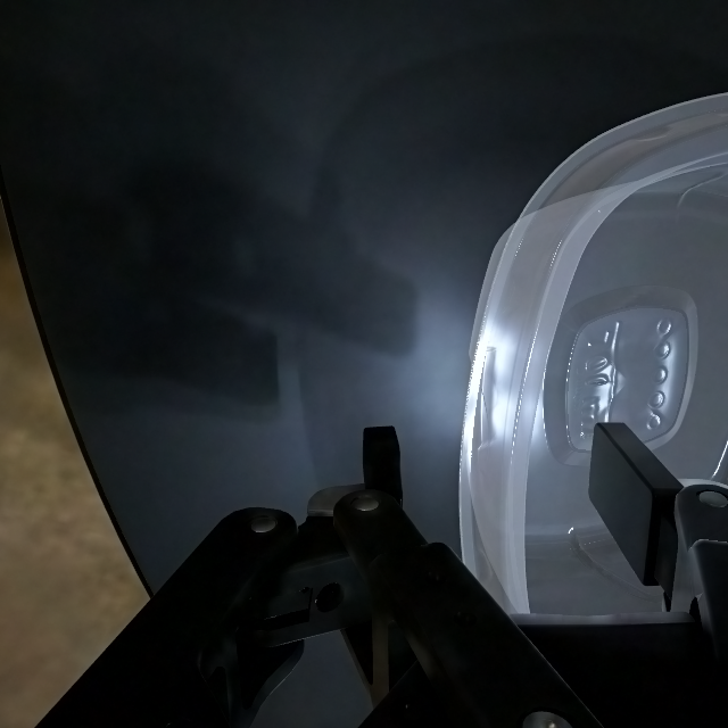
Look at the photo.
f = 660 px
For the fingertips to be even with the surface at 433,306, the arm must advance 4.1 centimetres.
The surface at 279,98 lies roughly 10.5 centimetres from the fingertips.
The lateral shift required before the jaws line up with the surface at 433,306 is 1.1 centimetres to the left.
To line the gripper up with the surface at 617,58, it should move 4.4 centimetres to the right and 10.1 centimetres up.
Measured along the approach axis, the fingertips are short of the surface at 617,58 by 6.2 centimetres.
